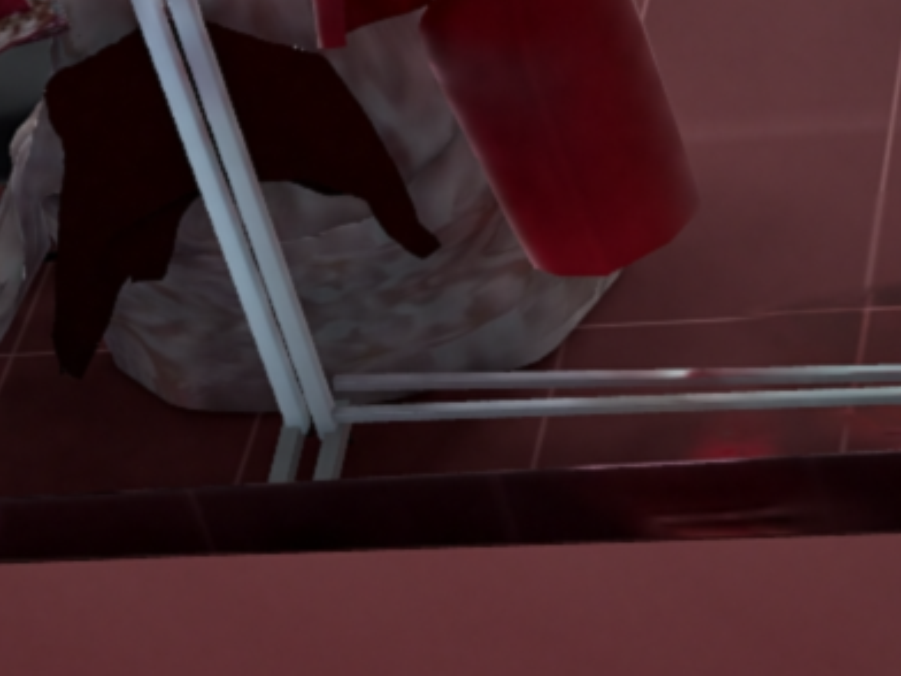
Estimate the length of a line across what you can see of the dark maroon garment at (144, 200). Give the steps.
Actual size ≈ 16.9 cm
Endpoints: (59, 203), (194, 199)
Size in pixels = √((194 − 59)² + (203 − 199)²) = 135 px
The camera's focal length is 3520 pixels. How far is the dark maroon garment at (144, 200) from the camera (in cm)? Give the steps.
Distance = focal length × actual size / size in pixels = 3520 × 16.9 / 135 = 440.7 cm
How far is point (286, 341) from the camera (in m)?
4.435
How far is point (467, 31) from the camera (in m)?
3.932
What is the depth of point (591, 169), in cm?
405.8
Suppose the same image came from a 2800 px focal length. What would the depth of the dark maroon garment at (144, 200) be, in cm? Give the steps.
Distance = focal length × actual size / size in pixels = 2800 × 16.9 / 135 = 350.5 cm
